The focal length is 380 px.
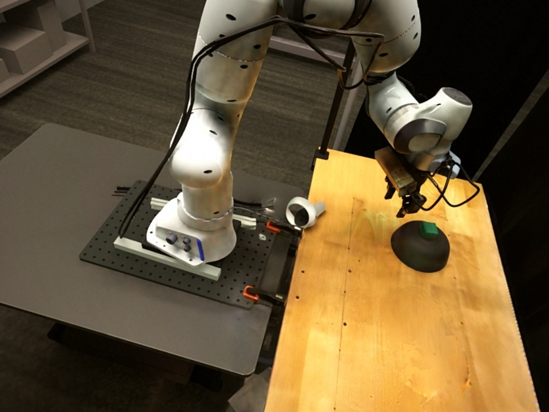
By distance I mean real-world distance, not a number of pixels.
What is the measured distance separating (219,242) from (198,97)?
0.359 meters

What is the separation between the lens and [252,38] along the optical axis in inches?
21.76

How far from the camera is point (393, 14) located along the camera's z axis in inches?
22.05

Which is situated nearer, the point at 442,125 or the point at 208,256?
the point at 442,125

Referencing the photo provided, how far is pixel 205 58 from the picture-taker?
0.581 meters

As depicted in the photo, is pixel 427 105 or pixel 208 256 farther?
pixel 208 256

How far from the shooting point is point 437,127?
775 millimetres

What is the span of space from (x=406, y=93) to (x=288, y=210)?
46.6cm

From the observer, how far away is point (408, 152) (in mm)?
802

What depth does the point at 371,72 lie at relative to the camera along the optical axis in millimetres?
772

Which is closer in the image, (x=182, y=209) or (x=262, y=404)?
(x=182, y=209)

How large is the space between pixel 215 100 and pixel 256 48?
0.111m

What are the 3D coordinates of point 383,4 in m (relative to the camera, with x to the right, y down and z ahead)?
(0.156, -0.290, 0.549)

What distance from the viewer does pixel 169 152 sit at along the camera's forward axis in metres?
0.637

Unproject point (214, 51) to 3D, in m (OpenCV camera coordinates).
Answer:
(-0.090, -0.229, 0.566)

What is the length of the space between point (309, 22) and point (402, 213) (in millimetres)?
645

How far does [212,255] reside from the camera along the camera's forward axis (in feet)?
3.029
